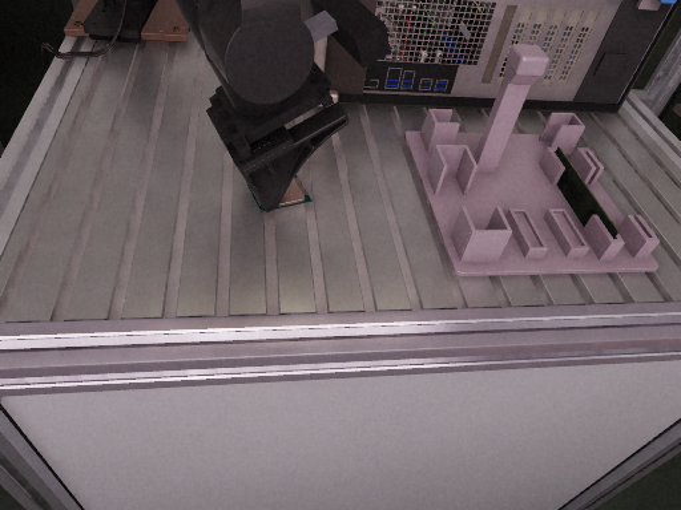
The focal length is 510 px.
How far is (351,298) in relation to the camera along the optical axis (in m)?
0.426

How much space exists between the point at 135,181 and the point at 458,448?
1.551 feet

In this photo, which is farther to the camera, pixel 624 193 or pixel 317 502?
pixel 317 502

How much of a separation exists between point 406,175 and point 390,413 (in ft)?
0.822

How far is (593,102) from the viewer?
2.208ft

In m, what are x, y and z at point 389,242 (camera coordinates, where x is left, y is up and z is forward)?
(-0.046, 0.012, 0.477)

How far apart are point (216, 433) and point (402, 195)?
0.303 meters

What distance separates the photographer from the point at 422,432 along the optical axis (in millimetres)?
563

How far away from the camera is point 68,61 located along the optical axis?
0.648 m

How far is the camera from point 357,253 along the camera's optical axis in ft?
1.555

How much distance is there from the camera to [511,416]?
561 mm

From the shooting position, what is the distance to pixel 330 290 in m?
0.429

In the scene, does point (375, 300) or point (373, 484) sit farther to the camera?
point (373, 484)

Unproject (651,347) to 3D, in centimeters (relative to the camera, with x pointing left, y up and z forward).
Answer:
(-27.1, -8.1, 44.3)

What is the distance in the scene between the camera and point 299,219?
1.588 ft

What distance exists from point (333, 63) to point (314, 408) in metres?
0.383

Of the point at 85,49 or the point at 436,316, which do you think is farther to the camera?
the point at 85,49
